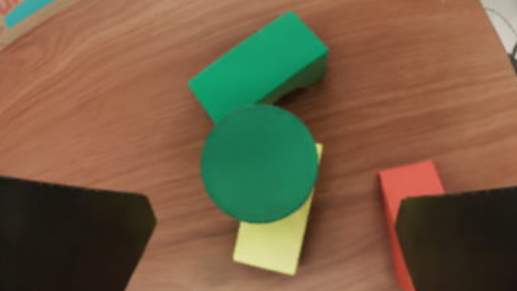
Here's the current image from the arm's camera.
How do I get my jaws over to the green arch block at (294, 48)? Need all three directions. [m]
0.006 m right, 0.030 m up, 0.071 m forward

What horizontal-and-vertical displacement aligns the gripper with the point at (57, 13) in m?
0.192 m left, 0.063 m up

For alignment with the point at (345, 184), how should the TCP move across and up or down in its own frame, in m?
0.031 m right, 0.033 m down

